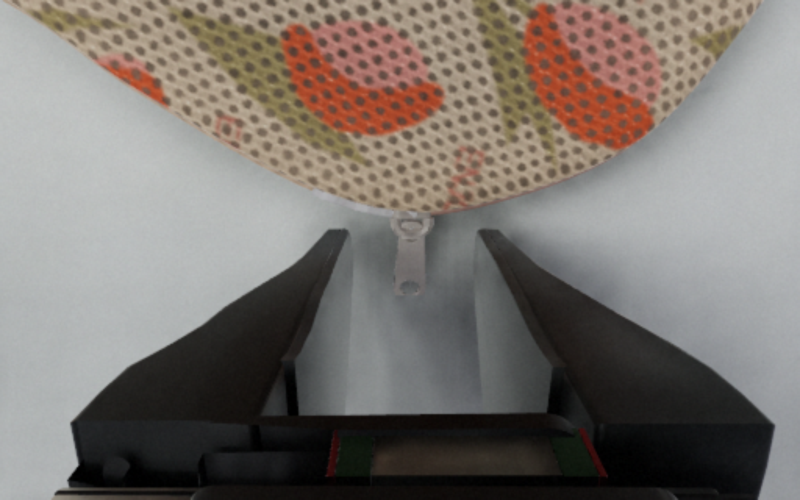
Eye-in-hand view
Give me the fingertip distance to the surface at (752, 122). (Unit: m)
0.098 m

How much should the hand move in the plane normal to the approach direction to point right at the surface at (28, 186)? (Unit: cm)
10.5 cm to the left, then 2.1 cm up

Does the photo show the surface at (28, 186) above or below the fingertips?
Above

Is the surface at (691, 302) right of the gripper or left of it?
Right

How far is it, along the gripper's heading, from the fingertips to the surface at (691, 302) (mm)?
9 mm

